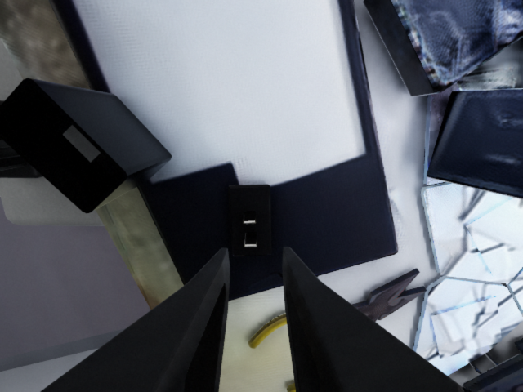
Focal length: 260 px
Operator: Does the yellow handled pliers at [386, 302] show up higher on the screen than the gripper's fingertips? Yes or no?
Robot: No.
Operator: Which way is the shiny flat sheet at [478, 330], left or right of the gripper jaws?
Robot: Looks like right.
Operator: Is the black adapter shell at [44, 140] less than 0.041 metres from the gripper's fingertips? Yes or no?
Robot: no
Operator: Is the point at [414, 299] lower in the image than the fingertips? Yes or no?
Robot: Yes.
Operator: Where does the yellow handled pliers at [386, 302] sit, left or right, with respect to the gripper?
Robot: From what I can see, right.
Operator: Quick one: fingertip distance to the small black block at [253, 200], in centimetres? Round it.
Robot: roughly 4 centimetres
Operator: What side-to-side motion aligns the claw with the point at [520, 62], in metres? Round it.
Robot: It's 0.13 metres to the right.
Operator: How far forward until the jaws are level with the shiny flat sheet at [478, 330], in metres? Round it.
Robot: About 0.02 metres.
